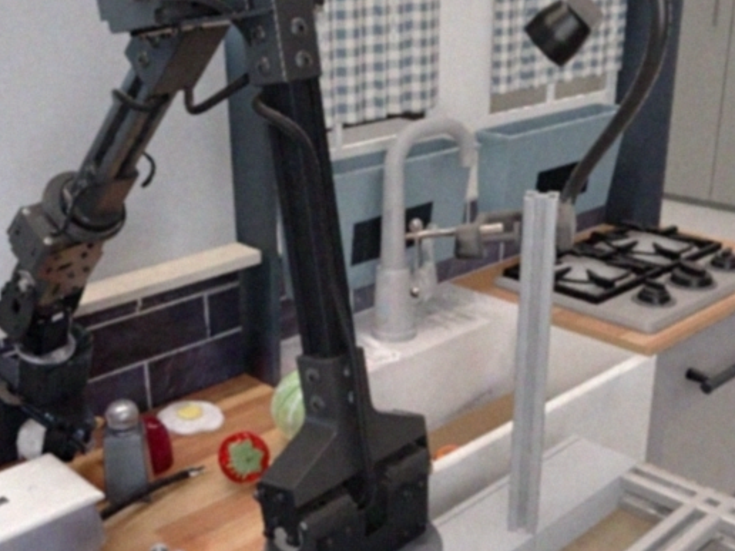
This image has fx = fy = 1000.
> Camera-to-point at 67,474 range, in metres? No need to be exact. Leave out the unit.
0.67
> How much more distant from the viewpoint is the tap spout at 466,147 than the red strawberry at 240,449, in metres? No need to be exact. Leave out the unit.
0.28
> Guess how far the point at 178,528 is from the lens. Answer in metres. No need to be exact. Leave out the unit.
0.72
